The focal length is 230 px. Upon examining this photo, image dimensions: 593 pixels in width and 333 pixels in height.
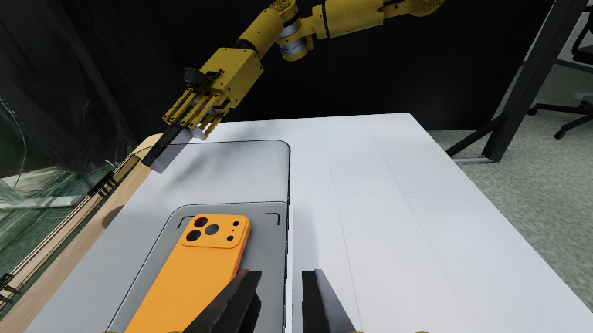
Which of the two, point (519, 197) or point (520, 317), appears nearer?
point (520, 317)

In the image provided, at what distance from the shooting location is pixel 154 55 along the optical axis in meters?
1.097

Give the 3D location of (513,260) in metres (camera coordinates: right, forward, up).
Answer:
(0.222, 0.235, -0.096)

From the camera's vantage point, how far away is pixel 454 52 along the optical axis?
1149 millimetres

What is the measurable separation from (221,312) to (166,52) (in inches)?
52.15

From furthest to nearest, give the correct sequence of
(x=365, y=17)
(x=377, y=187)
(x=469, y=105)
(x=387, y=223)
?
(x=469, y=105) > (x=365, y=17) > (x=377, y=187) > (x=387, y=223)

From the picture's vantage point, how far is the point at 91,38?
1.057 metres

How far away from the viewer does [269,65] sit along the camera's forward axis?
1162mm

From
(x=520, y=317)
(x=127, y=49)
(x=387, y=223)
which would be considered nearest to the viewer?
(x=520, y=317)

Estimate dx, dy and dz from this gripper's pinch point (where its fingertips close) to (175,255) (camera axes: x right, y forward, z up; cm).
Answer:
(-11.9, 11.1, -2.3)

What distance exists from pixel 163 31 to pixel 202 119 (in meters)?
0.444

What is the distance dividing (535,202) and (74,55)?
2.139 m

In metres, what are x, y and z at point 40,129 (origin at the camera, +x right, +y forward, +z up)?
(-1.438, 1.292, 0.206)

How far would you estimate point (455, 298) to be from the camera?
0.209m

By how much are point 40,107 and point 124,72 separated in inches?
18.93

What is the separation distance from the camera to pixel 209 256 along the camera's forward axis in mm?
241

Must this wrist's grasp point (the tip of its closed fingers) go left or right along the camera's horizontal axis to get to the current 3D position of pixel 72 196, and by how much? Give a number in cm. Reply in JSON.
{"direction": "left", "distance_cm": 115.2}

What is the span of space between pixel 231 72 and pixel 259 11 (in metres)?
0.854

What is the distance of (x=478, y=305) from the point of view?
204 mm

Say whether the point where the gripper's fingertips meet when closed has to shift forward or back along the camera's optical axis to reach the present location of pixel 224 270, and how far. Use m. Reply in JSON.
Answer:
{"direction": "forward", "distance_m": 0.095}

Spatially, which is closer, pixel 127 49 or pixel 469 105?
pixel 127 49

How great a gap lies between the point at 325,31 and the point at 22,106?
5.508 feet

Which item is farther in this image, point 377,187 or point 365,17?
point 365,17

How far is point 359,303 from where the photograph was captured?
210mm

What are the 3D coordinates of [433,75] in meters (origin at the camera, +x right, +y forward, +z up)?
(0.728, 1.222, 0.482)

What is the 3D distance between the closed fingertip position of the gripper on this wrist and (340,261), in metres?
0.127

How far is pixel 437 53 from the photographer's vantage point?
1.156 m
